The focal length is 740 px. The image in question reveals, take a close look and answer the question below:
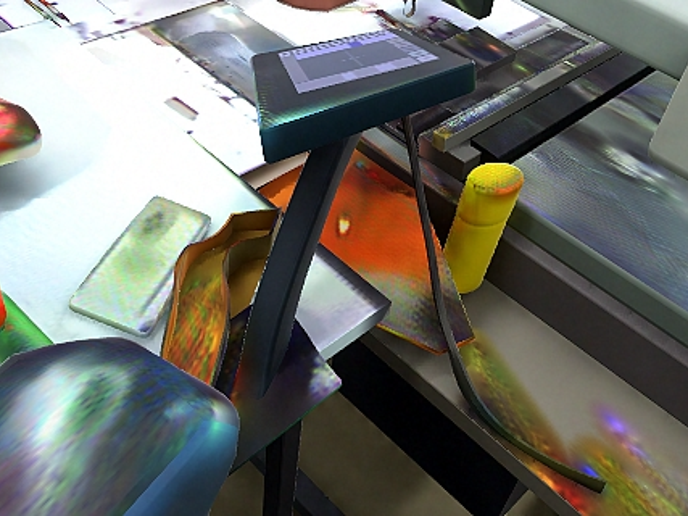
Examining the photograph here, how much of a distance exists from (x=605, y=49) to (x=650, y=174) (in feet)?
1.108

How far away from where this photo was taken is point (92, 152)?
3.216ft

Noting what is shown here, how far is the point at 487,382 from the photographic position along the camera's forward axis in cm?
92.5

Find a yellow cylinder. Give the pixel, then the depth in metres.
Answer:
(485, 194), 0.892 metres

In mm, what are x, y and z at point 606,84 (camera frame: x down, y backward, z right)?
(-286, -1202, 434)

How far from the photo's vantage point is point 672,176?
1.031m

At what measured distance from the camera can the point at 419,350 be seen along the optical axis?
95.2cm

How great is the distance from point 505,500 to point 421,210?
51.2cm

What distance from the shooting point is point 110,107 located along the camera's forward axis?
3.460 feet

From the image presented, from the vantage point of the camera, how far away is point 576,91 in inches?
46.32

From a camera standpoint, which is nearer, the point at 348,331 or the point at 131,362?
the point at 131,362

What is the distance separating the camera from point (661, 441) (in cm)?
88.8

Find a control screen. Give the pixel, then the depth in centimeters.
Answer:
[363, 91], 73.2 centimeters

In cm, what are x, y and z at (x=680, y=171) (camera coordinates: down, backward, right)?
(-12.1, -101.9, 47.4)

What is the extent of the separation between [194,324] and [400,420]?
0.595 metres

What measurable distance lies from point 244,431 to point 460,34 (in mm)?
886

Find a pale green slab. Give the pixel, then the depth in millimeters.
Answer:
(144, 289), 808 millimeters

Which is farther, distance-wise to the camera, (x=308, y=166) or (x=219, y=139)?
(x=219, y=139)

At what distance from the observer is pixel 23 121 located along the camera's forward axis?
33.75 inches

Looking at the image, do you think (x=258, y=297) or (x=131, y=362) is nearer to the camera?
(x=131, y=362)
